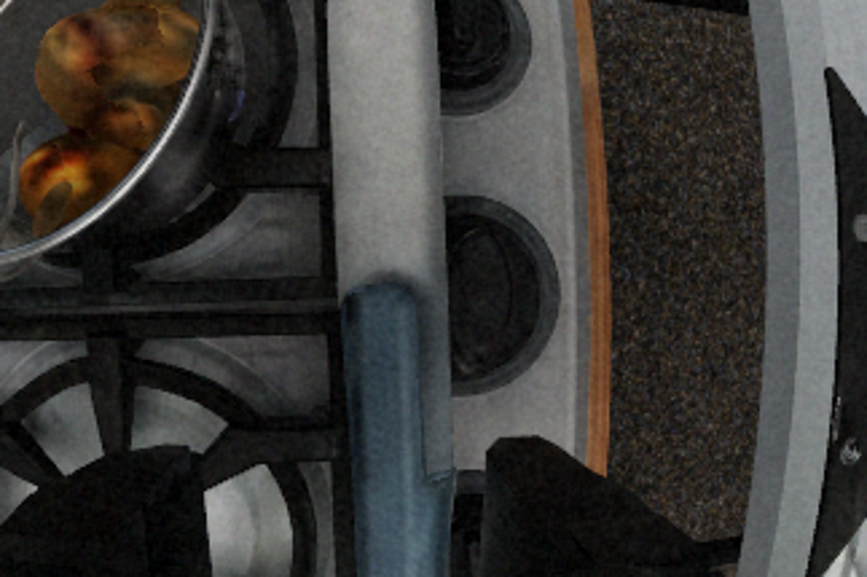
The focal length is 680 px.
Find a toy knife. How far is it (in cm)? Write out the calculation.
Position in the image: (361, 63)
Edges: (335, 265), (444, 261)
Apparent span = √((444 − 335)² + (265 − 261)²) = 109 px
Physical span ≈ 2.9 cm
Depth = focal length × physical span ÷ apparent span = 680 × 2.9 ÷ 109 = 18.1 cm
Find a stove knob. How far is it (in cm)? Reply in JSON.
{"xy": [503, 299], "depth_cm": 17.5}
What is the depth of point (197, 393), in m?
0.186
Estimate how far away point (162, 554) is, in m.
0.080
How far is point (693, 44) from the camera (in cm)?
71.7
